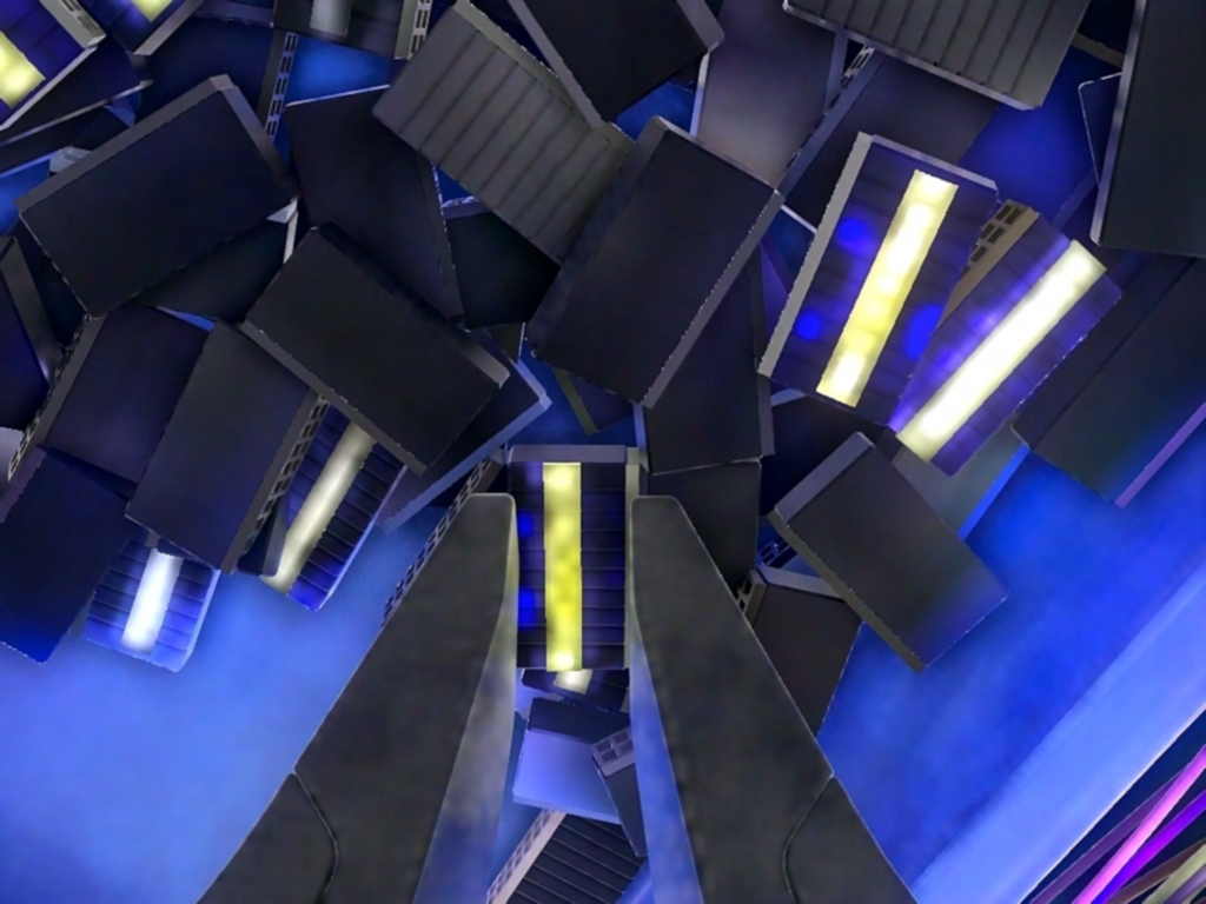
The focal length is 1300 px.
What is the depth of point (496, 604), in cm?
10.2
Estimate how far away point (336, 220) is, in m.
0.119
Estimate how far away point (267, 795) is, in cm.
14.9
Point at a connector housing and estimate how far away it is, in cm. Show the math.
Position in the image: (809, 585)
Edges: (772, 510), (919, 671)
Size in the image = √((919 - 772)² + (671 - 510)²) = 218 px
Physical size ≈ 2.2 cm
Distance = focal length × physical size / size in the image = 1300 × 2.2 / 218 = 13.1 cm
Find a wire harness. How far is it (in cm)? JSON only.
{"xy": [1134, 816], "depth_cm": 14.7}
